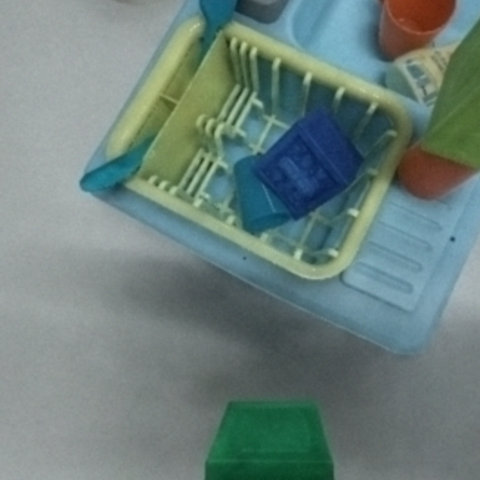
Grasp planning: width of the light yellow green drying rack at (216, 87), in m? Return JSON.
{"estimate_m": 0.181}

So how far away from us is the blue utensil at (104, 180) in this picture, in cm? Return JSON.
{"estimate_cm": 16.5}

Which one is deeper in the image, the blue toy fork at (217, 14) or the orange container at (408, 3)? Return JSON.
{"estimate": "orange container"}

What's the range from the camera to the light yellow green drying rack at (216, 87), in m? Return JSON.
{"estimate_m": 0.217}

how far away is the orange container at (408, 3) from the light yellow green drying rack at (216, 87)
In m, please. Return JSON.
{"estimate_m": 0.198}

